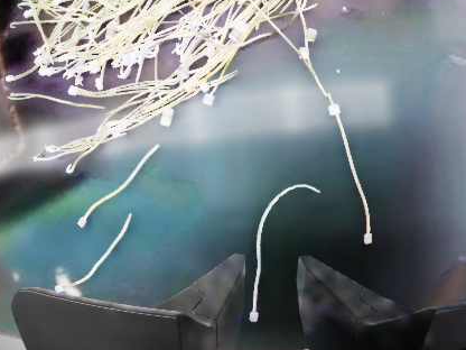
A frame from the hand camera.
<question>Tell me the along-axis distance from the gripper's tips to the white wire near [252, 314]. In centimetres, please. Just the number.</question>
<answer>2.6</answer>
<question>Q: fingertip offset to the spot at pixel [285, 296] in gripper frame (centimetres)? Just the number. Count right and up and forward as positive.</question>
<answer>+1.0, -3.3, +3.1</answer>
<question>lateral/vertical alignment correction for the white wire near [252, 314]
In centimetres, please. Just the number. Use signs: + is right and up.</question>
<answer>-0.6, -4.1</answer>
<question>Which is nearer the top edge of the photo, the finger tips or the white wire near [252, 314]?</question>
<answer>the finger tips</answer>
